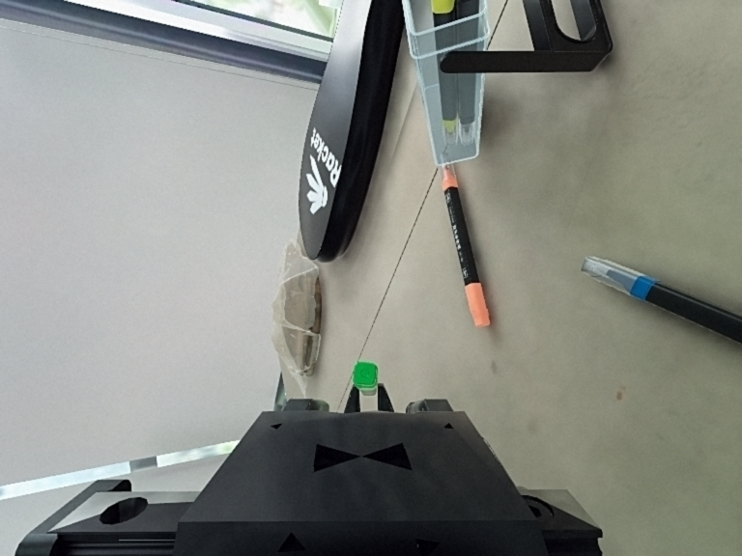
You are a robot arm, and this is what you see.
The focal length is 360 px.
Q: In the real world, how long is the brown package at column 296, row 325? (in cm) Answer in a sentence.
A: Along its longest axis, the brown package at column 296, row 325 measures 29.0 cm.
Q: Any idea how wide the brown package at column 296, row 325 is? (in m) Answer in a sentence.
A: The brown package at column 296, row 325 is roughly 0.084 m across.
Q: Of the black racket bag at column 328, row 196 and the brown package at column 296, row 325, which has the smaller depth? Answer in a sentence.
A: Comparing the black racket bag at column 328, row 196 with the brown package at column 296, row 325, the nearer to the camera is the black racket bag.
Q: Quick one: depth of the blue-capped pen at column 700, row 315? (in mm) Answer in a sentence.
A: The depth of the blue-capped pen at column 700, row 315 is 149 mm.
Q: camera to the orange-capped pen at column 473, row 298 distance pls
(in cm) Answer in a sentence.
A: The orange-capped pen at column 473, row 298 has a depth from the camera of 27.1 cm.
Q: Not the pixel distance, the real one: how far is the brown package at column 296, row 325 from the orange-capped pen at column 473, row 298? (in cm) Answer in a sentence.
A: The distance from the brown package at column 296, row 325 to the orange-capped pen at column 473, row 298 is 41.2 cm.
